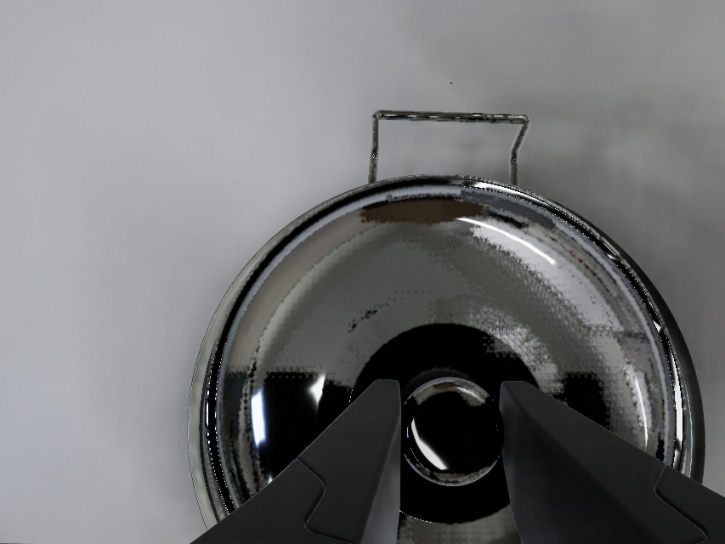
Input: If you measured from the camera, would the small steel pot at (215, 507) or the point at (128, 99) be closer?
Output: The small steel pot at (215, 507).
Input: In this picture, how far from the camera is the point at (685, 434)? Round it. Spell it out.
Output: Five inches.
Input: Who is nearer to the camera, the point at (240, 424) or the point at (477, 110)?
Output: The point at (240, 424).
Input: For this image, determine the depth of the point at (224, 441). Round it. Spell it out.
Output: Five inches.
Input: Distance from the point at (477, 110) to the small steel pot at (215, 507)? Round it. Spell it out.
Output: Five inches.
